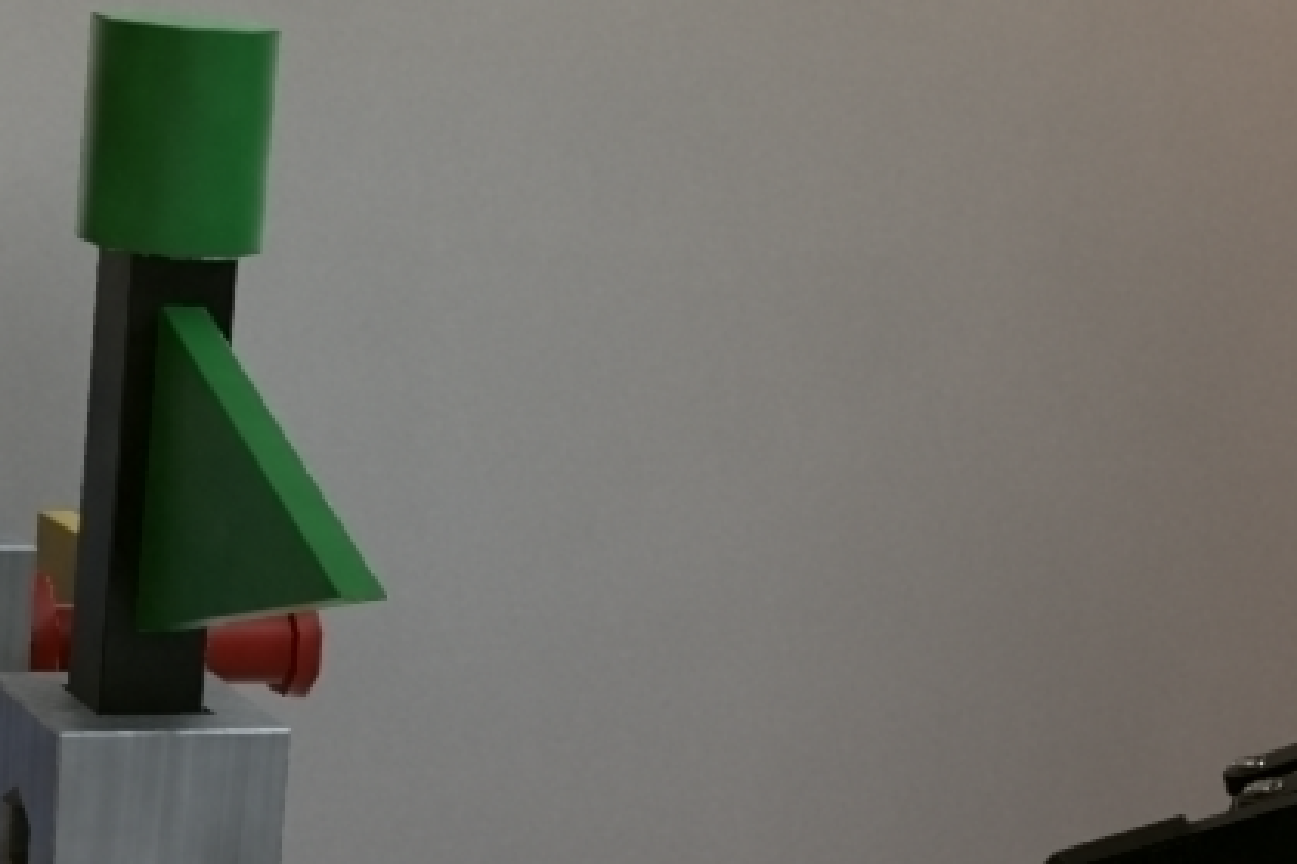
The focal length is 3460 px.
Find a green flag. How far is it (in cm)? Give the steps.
Position in the image: (187, 555)
Endpoints: (227, 621), (236, 22)
Apparent size = √((236 - 227)² + (621 - 22)²) = 599 px
Real size ≈ 4.7 cm
Distance from the camera = focal length × real size / apparent size = 3460 × 4.7 / 599 = 27.1 cm
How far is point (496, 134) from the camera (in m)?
1.10
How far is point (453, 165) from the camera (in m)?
1.10
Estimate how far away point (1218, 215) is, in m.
1.25
